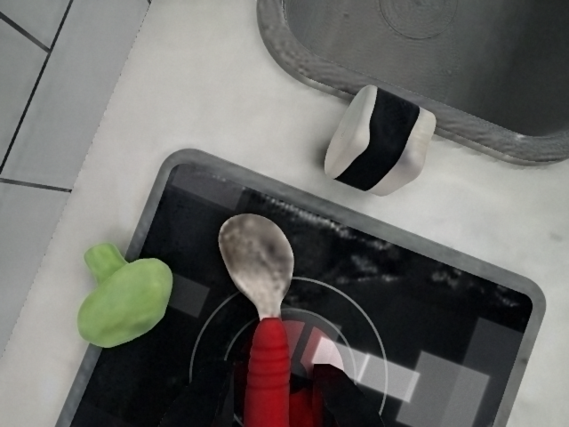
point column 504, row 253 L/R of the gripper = Right
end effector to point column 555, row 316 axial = 0.006 metres
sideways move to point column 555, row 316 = Right by 0.136 metres
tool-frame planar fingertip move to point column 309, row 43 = Right by 0.023 metres, up by 0.204 metres
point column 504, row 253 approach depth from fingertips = 0.006 metres
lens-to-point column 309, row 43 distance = 0.198 metres
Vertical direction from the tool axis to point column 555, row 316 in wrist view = Up
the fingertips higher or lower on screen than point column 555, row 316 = Lower
